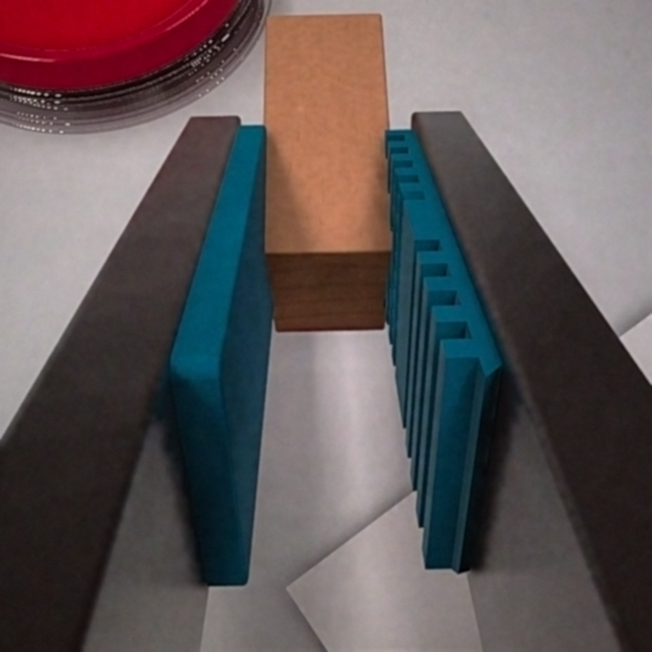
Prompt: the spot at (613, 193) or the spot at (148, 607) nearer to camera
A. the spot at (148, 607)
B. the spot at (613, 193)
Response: A

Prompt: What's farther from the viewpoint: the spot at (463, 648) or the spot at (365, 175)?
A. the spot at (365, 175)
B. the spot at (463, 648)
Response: B

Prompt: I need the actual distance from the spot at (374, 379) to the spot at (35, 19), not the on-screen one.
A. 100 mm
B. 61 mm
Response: A

